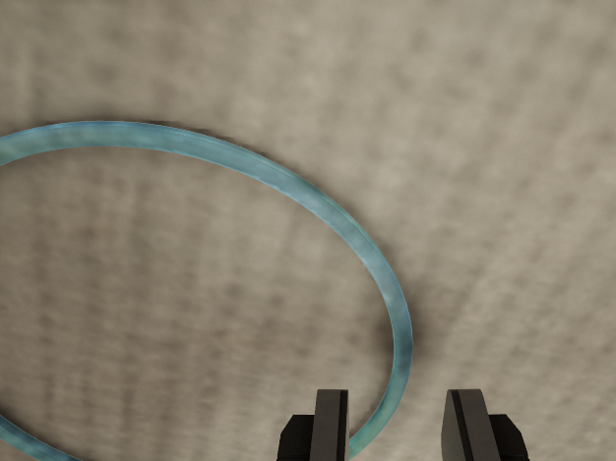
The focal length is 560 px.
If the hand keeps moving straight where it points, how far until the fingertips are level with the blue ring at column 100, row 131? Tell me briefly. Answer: Still 1.1in.
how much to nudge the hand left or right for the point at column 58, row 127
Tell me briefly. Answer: Should be 2.7in left.
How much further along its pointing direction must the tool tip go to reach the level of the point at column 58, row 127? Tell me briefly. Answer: Around 1.1in to go.
